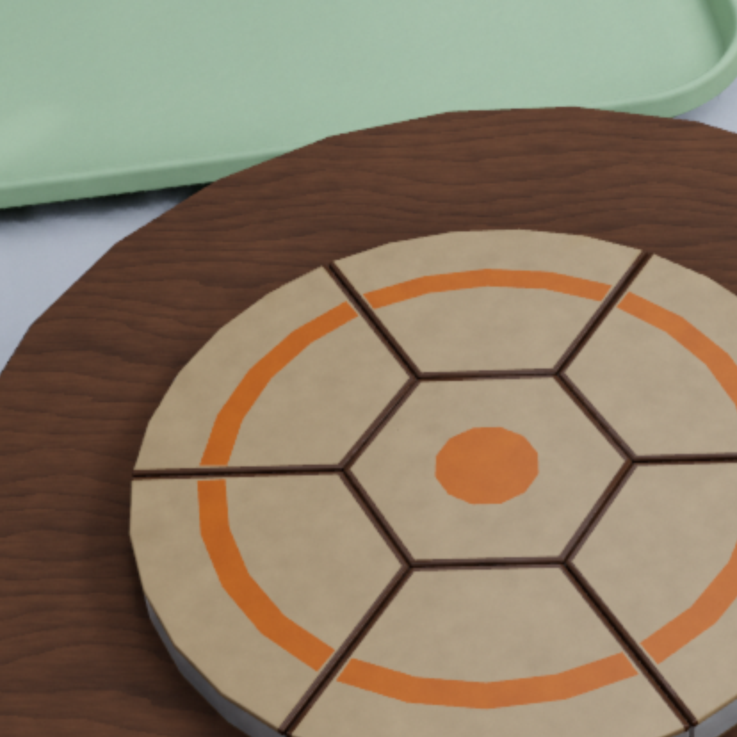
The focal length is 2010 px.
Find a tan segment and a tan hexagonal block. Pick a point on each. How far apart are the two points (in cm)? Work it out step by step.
Tan segment: pixel (520, 296), depth ≈ 38.2 cm
Tan hexagonal block: pixel (515, 477), depth ≈ 34.8 cm
Difference across the image ≈ 3.1 cm
Depth difference = 38.2 - 34.8 = 3.4 cm
Straight-line distance = √(difference across the image² + depth difference²) = √(3.1² + 3.4²) = 4.6 cm
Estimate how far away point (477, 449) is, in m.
0.353
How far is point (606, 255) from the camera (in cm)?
38.9
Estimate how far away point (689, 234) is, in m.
0.406
